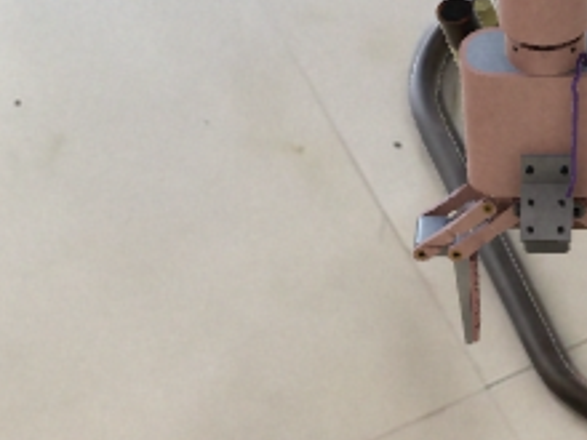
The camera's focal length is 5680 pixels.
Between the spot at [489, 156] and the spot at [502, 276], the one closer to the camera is the spot at [489, 156].
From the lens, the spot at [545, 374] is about 4.33 meters away.
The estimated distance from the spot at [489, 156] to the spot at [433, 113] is 1.50 meters.
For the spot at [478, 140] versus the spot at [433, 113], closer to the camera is the spot at [478, 140].
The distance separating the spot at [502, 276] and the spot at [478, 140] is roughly 1.42 meters.
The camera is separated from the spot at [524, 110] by 2.94 meters.
